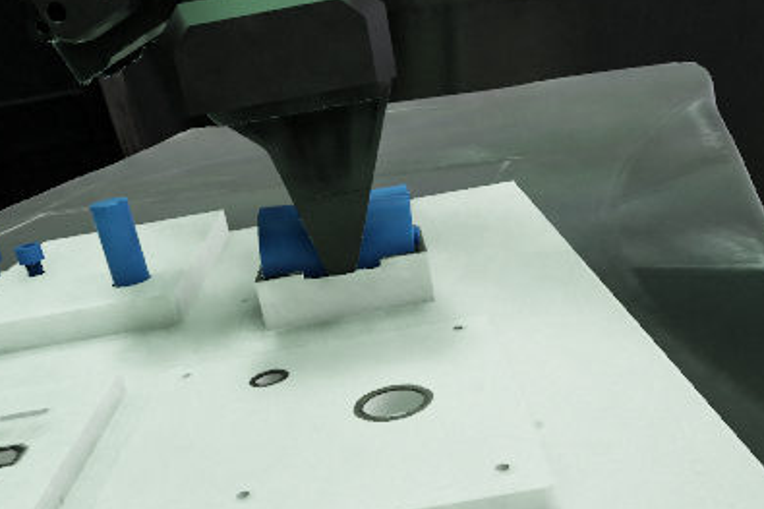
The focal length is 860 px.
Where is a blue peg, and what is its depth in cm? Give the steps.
Location: (118, 246)
Edge pixels: (107, 199), (133, 286)
Span in pixels = √((133 − 107)² + (286 − 199)²) = 91 px
Physical span ≈ 3.8 cm
Depth = focal length × physical span ÷ span in pixels = 860 × 3.8 ÷ 91 = 35.9 cm
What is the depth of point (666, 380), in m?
0.240
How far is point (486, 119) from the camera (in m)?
0.770
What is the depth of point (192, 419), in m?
0.248
